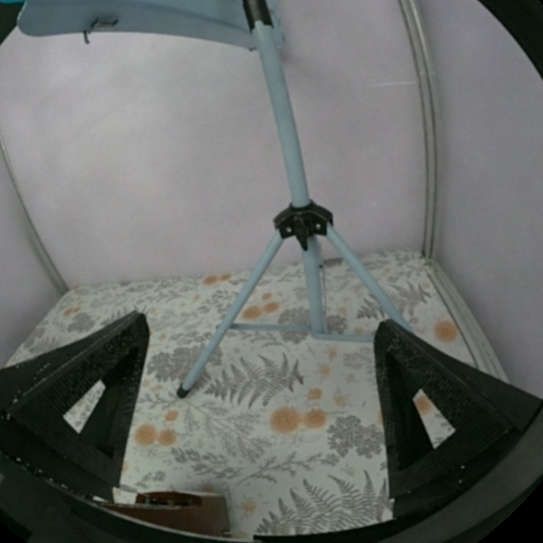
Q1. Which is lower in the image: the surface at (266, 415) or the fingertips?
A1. the surface at (266, 415)

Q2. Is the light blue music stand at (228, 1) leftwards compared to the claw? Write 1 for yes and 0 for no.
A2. 1

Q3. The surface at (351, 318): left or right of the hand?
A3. right

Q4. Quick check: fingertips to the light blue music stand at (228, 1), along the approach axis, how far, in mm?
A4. 218 mm

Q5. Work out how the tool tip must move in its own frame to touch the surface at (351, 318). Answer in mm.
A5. right by 158 mm, then down by 231 mm, then forward by 257 mm

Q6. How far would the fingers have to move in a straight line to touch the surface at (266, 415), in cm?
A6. 29.0 cm

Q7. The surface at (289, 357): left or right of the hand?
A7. right

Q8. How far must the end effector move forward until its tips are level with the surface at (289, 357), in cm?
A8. 19.6 cm

